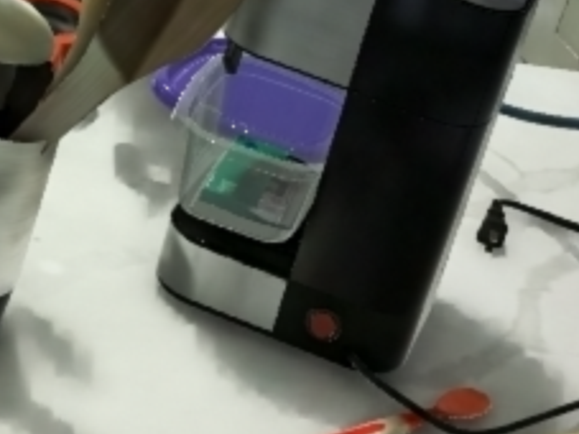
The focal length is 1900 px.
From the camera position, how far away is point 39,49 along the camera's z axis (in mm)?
1056

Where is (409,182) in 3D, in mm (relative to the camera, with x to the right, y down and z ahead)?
(70, -20, 1110)

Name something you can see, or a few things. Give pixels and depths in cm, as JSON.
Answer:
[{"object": "coffee machine", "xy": [332, 1], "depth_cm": 107.8}]

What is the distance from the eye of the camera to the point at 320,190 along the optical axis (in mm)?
1128

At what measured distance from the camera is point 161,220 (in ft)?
4.180

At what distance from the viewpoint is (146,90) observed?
144.5cm

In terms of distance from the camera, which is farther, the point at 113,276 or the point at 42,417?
the point at 113,276

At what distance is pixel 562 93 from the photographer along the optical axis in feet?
5.500

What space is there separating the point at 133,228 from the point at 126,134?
0.136 metres

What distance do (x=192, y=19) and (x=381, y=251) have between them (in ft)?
0.736

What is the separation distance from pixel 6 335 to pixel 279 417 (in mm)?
165

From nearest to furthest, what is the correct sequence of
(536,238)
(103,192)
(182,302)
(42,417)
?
(42,417) < (182,302) < (103,192) < (536,238)

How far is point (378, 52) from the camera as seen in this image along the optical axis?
108.3 cm

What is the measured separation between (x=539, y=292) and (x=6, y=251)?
0.441m

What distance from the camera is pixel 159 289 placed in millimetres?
1196

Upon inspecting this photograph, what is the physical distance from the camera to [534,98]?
1648mm

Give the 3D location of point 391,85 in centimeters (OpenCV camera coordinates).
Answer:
(5.8, -7.5, 108.9)
